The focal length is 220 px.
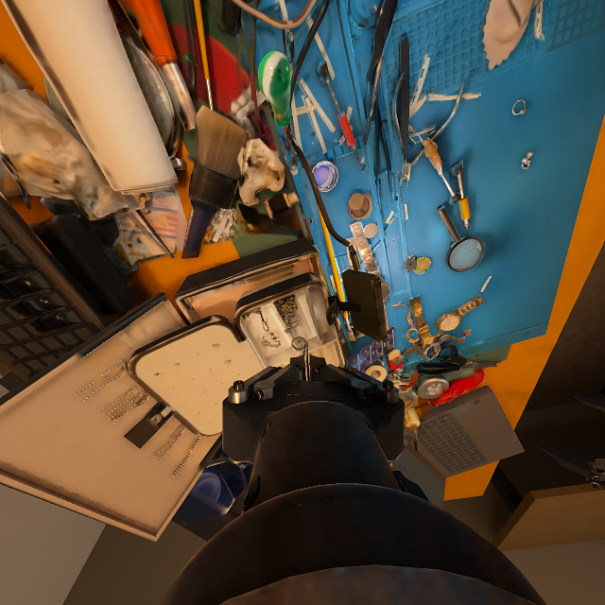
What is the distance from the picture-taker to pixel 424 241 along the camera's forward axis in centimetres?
30.7

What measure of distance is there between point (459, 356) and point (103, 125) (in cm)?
57.2

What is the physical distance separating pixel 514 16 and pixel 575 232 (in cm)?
27.9

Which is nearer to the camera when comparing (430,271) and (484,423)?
(430,271)

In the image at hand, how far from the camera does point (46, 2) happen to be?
14.3 centimetres

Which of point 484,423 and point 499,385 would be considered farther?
point 484,423

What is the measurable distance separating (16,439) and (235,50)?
378mm

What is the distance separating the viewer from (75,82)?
0.16 metres

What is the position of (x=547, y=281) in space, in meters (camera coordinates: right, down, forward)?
(0.395, -0.034, 0.347)

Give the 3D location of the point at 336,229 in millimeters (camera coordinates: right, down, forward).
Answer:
(46, -100, 294)

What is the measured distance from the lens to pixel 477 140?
0.25 m

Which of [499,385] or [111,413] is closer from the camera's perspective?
[111,413]

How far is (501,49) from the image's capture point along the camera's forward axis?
213 mm

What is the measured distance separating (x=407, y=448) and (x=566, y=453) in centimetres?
28.9

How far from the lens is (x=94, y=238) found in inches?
9.32

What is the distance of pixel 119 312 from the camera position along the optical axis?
253mm

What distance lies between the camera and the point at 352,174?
26.2 centimetres
